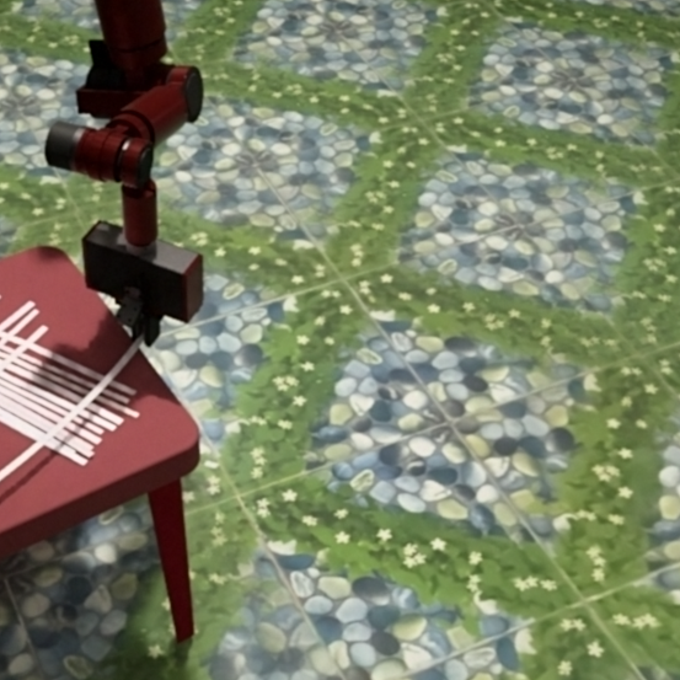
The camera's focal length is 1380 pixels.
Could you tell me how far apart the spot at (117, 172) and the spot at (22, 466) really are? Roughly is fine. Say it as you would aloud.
Thirty-eight centimetres

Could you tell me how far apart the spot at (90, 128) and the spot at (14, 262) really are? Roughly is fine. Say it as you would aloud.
Thirty-nine centimetres

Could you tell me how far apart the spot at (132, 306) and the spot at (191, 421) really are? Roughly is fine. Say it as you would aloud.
Sixteen centimetres

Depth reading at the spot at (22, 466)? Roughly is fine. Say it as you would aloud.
One hundred sixty-five centimetres

